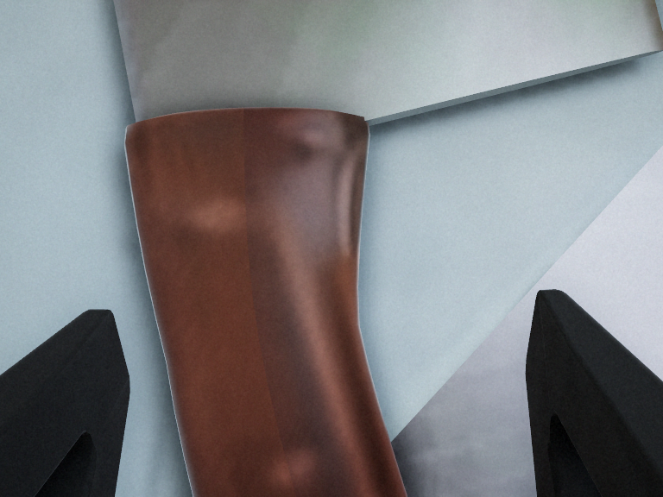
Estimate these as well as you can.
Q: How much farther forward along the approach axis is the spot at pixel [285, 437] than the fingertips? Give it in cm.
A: Roughly 0.5 centimeters ahead of the tips.
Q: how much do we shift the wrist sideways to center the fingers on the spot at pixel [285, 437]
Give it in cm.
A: Just about 0.7 centimeters left.
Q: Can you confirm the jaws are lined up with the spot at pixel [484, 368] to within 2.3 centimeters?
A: no
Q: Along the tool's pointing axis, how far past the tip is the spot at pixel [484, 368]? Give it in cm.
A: Looks like 2.6 centimeters.
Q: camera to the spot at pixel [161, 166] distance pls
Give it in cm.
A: Around 14.1 centimeters.
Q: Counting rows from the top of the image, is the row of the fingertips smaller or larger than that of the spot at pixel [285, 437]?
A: The row number is smaller for the fingertips.
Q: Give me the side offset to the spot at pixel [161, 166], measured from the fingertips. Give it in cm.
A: That's 2.9 centimeters left.
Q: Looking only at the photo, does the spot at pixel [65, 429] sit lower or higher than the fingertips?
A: In the photo, the spot at pixel [65, 429] appears lower than the fingertips.
